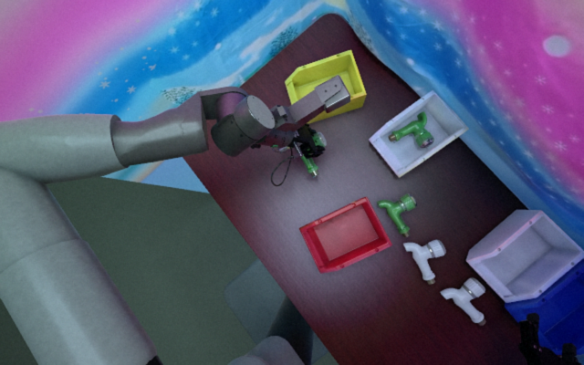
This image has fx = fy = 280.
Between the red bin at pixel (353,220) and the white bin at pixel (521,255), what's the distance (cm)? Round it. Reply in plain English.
Looks like 40 centimeters.
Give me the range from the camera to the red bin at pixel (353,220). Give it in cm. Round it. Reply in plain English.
71 centimeters or so.
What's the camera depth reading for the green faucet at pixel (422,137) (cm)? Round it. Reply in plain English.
Looks like 68 centimeters.
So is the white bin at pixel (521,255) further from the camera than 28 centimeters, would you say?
yep
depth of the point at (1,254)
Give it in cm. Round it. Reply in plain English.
Maybe 29 centimeters.
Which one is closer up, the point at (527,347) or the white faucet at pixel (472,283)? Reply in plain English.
The point at (527,347) is in front.
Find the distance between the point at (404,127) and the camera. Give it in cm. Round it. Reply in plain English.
Its depth is about 70 centimeters.
